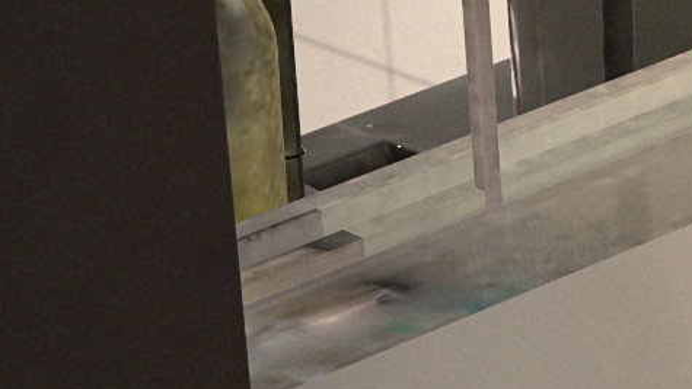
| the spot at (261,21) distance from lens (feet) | 7.2 |
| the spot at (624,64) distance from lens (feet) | 6.7 |
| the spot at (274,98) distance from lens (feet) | 7.3 |
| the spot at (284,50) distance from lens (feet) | 7.5 |
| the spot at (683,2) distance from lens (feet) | 7.8 |
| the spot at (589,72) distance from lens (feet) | 8.1 |
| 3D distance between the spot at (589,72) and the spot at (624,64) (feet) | 1.3 |
